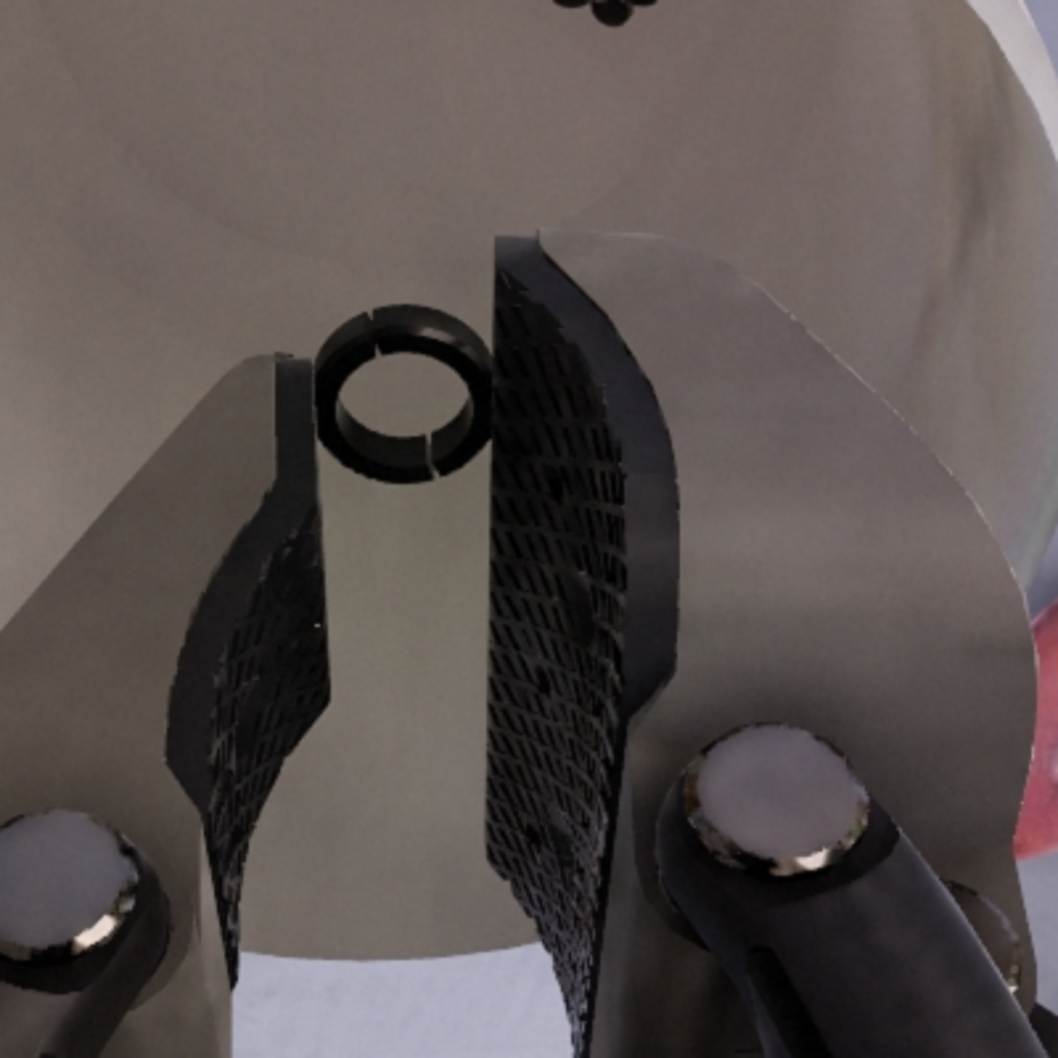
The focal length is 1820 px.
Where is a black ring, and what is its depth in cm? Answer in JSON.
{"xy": [390, 329], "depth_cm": 12.4}
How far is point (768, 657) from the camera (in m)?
0.086
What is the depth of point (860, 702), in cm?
8.7
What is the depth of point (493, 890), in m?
0.163
